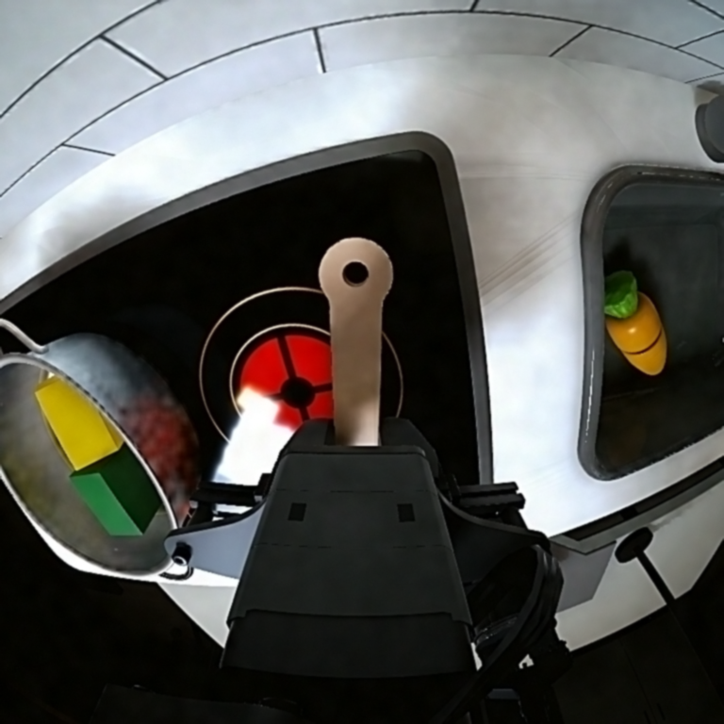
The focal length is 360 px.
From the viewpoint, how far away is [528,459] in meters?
0.172

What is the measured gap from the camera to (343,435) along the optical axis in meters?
0.125

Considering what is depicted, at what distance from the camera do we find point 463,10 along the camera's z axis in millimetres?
69

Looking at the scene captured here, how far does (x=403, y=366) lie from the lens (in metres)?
0.148

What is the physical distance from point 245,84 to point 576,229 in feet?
0.484

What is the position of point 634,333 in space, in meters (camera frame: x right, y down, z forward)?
(0.165, -0.017, 0.171)

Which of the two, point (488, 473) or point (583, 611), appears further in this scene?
point (583, 611)

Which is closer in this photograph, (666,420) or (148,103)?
(148,103)

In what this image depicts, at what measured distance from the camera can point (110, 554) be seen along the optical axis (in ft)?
0.452

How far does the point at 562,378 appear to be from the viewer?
0.155 metres

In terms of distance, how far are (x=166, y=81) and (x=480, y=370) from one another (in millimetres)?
164

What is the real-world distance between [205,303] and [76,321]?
0.078 metres

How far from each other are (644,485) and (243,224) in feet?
0.946

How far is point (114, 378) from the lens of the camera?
11.3 centimetres

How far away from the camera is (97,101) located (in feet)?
0.224

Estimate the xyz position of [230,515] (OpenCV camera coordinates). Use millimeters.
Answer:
(-39, 46, 95)

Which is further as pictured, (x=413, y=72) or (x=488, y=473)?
(x=488, y=473)
